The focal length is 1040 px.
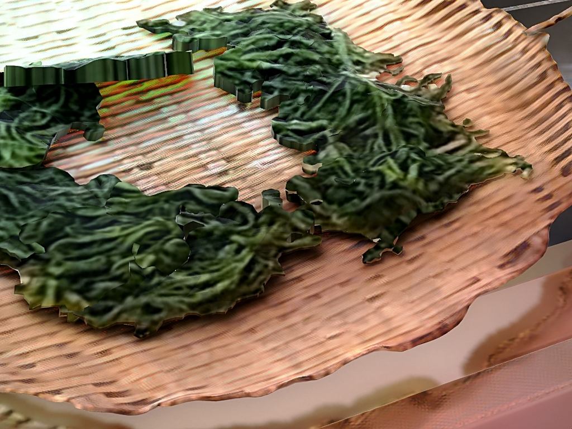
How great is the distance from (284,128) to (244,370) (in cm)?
22.9

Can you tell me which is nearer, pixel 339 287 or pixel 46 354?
pixel 46 354

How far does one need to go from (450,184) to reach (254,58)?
0.198 m

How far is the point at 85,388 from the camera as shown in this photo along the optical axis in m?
0.517

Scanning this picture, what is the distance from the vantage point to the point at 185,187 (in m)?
0.649

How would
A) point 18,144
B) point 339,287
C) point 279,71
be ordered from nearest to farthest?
point 339,287
point 18,144
point 279,71

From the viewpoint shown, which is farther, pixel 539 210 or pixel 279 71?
pixel 279 71

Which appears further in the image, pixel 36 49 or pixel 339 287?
pixel 36 49

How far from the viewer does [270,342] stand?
1.819 feet

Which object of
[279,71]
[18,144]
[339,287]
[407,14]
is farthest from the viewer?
[407,14]

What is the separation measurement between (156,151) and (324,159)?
0.116 metres

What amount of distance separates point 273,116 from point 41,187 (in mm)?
175

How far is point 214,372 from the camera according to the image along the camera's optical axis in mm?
531

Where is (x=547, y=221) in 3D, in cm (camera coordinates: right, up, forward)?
(14.8, -0.4, 59.2)

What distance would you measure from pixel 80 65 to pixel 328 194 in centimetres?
19.8

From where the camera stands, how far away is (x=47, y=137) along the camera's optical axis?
69.7 cm

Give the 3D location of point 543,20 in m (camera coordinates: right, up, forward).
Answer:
(0.245, 0.184, 0.991)

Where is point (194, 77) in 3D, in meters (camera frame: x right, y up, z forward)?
(-0.068, 0.102, 0.777)

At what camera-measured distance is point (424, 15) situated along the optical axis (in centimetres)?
80.6

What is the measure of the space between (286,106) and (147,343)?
235mm

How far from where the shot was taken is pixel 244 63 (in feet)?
2.489

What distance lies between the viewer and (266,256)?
60.9cm

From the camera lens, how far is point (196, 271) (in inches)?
23.40
